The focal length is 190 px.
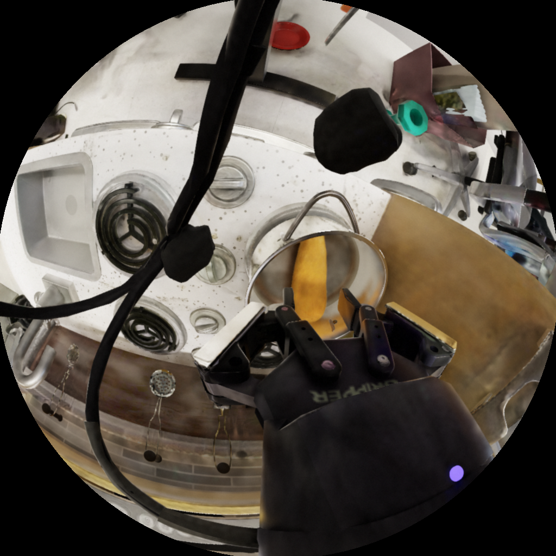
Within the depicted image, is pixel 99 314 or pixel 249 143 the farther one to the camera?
pixel 99 314

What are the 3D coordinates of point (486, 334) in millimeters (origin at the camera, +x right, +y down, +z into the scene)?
(142, 39, 72)

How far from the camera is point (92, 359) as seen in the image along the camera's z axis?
9.34 inches

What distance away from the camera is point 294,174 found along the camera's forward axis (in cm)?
17.2

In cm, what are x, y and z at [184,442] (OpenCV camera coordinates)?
(-13.9, 24.5, 19.1)

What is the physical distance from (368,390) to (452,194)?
1124 mm

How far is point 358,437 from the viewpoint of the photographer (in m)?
0.028

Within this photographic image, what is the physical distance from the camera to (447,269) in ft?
0.379

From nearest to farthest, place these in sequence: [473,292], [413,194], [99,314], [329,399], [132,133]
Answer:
[329,399], [473,292], [132,133], [413,194], [99,314]

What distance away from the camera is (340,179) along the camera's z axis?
0.584 ft

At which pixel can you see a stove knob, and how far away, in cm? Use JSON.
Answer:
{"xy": [201, 325], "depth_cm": 25.3}

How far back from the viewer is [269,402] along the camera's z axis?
0.196 feet

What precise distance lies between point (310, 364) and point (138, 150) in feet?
0.765

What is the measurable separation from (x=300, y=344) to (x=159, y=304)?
0.760ft

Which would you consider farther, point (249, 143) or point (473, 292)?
point (249, 143)

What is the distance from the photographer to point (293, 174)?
171 millimetres

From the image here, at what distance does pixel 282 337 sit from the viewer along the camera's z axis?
12.4 cm

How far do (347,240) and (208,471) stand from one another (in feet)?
1.184
